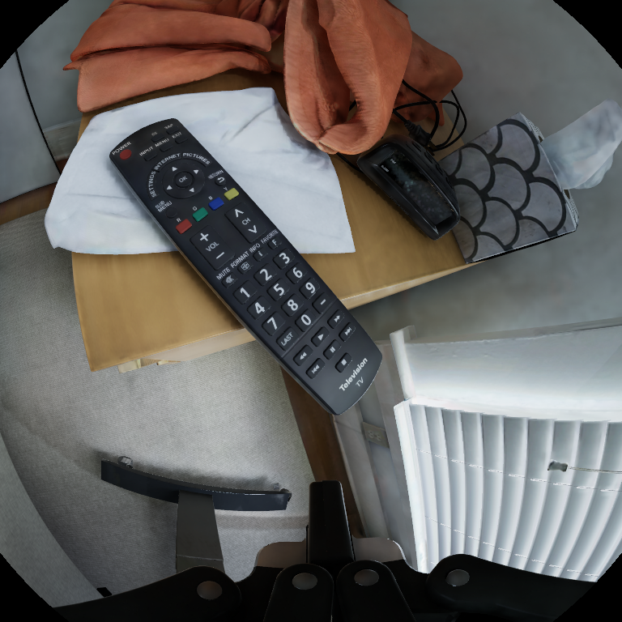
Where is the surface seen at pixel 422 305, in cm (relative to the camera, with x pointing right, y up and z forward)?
(23.4, 1.1, 53.7)

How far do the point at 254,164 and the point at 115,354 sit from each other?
146mm

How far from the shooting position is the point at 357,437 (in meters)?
0.883

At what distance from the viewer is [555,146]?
135mm

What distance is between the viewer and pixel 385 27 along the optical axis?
0.152 meters

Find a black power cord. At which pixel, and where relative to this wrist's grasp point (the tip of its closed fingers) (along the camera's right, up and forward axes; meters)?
(415, 129), offset (0.108, 0.262, 0.152)

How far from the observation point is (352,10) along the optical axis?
110 millimetres

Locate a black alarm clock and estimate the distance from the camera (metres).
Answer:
(392, 168), 0.189 metres

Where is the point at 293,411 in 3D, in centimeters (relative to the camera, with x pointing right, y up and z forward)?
(-6.4, -37.3, 95.6)

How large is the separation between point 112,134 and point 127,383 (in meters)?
0.823

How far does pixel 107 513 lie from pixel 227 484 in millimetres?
490

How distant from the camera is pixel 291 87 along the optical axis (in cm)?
15.4

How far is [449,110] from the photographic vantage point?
1.115 ft

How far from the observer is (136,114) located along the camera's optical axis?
4.97 inches

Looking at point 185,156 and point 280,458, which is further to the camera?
point 280,458

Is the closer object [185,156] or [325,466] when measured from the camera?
[185,156]

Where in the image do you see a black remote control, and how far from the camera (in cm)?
(170,167), 12.1 cm

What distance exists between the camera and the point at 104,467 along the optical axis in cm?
55.1

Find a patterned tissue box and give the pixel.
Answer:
(507, 178)

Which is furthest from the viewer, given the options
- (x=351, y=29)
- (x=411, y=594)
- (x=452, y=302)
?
(x=452, y=302)

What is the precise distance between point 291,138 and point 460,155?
6.44 inches
